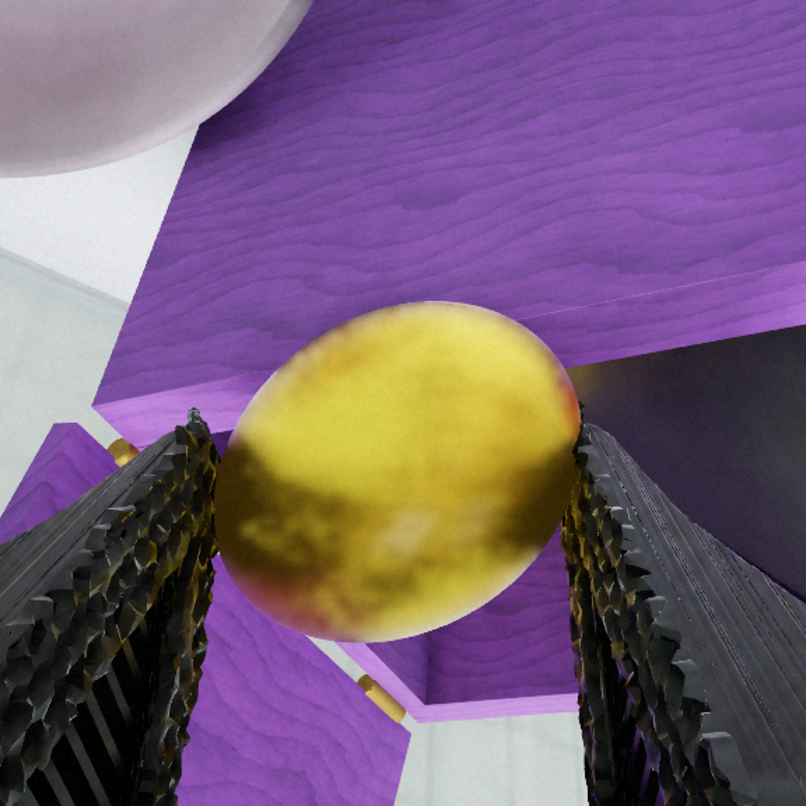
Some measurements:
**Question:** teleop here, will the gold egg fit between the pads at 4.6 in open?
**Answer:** yes

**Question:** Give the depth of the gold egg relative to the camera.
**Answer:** ~4.4 in

